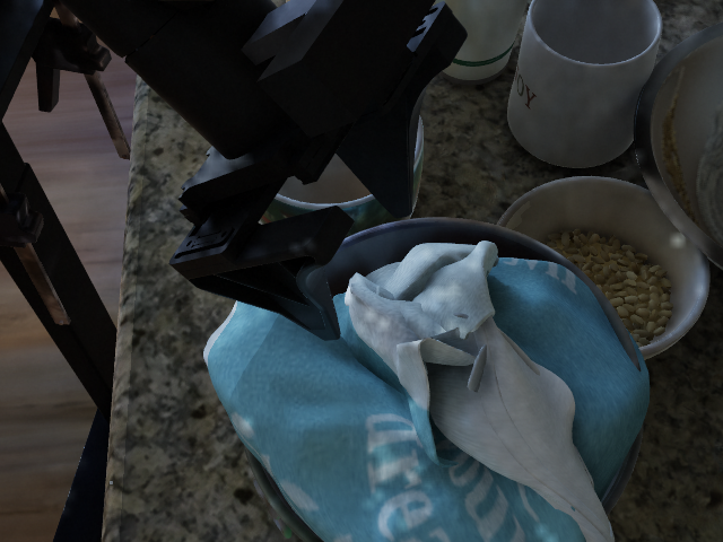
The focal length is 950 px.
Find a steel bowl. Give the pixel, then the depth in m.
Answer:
[684,111], 0.667 m

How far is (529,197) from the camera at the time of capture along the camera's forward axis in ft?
1.965

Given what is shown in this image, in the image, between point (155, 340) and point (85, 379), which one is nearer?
point (155, 340)

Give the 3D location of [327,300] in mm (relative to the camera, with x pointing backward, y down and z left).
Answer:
(-404, 13, 15)

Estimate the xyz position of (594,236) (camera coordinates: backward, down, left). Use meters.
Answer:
(-0.616, -0.022, -0.152)

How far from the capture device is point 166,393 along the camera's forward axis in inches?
23.76

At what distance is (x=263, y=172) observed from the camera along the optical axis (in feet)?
1.155

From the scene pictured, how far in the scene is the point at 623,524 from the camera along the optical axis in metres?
0.550

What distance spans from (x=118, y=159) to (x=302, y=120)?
162.3 centimetres

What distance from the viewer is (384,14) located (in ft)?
0.965

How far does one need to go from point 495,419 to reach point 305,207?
0.212 m

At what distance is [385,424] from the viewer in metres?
0.440

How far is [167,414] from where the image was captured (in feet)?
1.954

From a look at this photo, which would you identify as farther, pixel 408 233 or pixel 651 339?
pixel 651 339

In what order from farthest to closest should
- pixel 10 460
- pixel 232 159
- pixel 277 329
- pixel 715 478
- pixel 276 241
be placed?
pixel 10 460 > pixel 715 478 > pixel 277 329 > pixel 232 159 > pixel 276 241

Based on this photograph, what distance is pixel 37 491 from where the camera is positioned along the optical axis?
4.901 feet

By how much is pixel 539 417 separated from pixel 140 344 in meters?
0.309

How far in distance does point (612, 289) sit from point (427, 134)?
19.5cm
